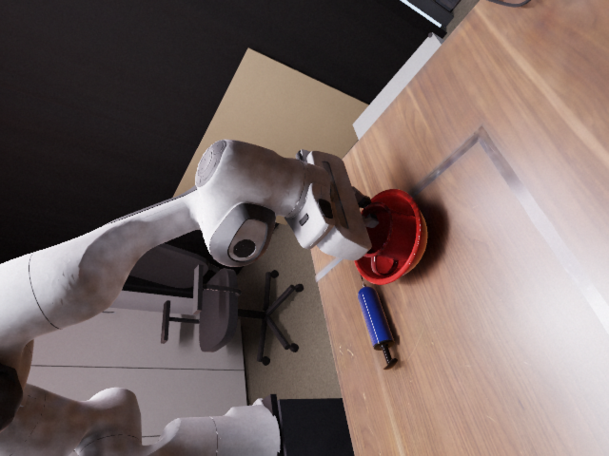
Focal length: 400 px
The picture puts the blue air pump @ 381,340 at a depth of 663 millimetres.
Comparing point 186,72 with point 515,103, the nearer to the camera is point 515,103.
In camera coordinates, point 447,0 has a depth of 1911 millimetres.
From the viewpoint of this photo, point 131,215 is 624 millimetres away.
A string stretched from the blue air pump @ 381,340 to point 131,215 would measure 444 millimetres.
The range from the camera to point 230,42 is 1836 millimetres.
Between point 515,103 and point 176,210, the distance is 530 millimetres.
The picture puts point 176,210 at a depth of 638 millimetres.
